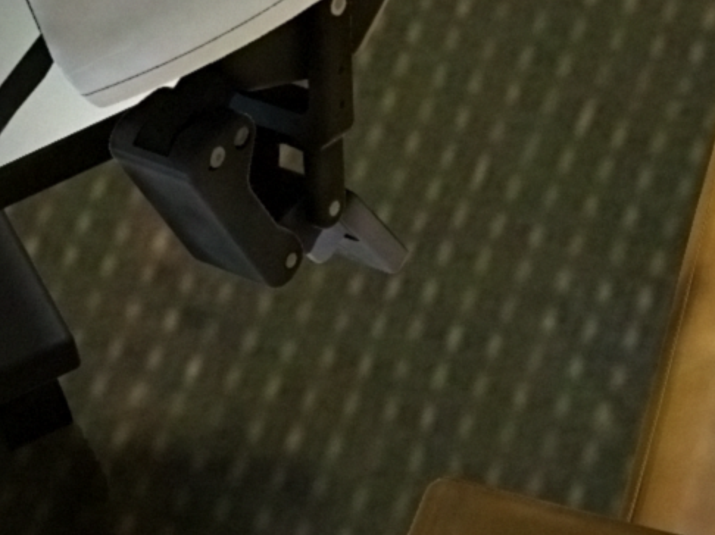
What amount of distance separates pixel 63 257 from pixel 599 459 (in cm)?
35.2

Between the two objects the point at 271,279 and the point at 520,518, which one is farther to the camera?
the point at 520,518

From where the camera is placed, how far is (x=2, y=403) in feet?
7.271

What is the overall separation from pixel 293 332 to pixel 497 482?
6.30 inches

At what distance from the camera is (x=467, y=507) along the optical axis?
4.806 feet

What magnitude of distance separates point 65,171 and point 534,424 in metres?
0.779

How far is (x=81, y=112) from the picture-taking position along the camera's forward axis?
60.04 inches

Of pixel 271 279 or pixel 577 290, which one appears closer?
pixel 271 279

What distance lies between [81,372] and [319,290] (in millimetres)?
148

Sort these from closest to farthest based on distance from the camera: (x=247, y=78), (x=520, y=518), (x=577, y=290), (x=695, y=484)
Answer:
(x=247, y=78)
(x=520, y=518)
(x=695, y=484)
(x=577, y=290)

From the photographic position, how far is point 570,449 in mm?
2259

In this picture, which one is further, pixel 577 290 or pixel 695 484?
pixel 577 290

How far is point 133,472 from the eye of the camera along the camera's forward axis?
7.482 ft

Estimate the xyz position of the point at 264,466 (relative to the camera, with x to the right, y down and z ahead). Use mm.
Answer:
(-54, 114, 2274)

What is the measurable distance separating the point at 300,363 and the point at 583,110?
239 millimetres

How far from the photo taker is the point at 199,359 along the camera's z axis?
7.604 ft

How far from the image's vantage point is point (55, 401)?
7.376ft

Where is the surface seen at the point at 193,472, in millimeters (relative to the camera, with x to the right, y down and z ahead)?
(-94, 118, 2276)

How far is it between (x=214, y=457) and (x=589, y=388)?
220 mm

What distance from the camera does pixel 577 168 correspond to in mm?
2364

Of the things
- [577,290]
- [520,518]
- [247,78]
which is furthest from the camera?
[577,290]

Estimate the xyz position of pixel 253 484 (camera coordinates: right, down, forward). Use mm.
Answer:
(-59, 124, 2268)

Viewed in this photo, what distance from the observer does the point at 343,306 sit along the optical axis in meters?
2.327
